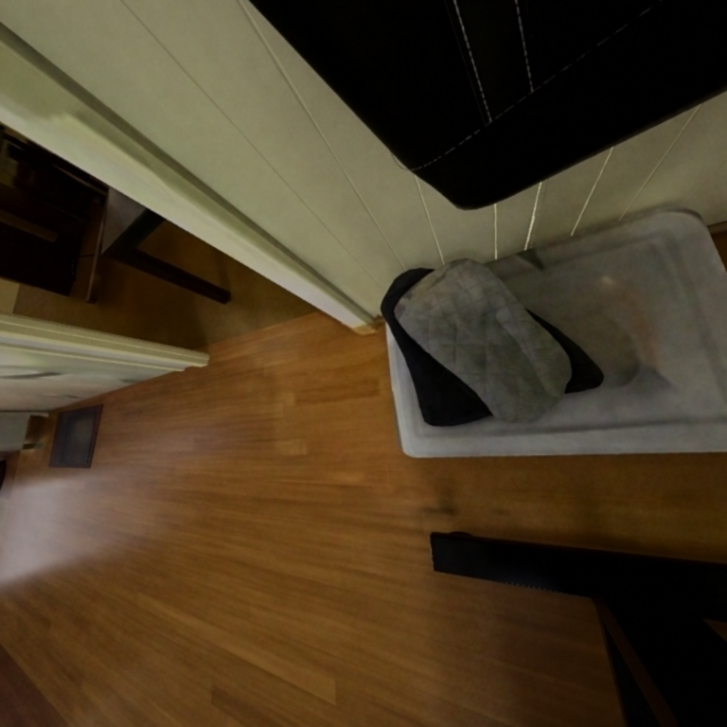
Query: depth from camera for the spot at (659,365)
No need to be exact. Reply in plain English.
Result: It's 41 cm away.
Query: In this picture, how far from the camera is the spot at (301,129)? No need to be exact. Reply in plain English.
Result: About 29 cm from the camera.
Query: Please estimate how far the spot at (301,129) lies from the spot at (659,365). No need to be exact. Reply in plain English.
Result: My estimate is 64 cm.
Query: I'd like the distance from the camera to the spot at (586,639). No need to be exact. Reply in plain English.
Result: Somewhere near 50 cm.
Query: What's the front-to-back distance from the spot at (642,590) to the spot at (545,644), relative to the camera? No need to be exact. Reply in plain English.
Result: That's about 17 cm.
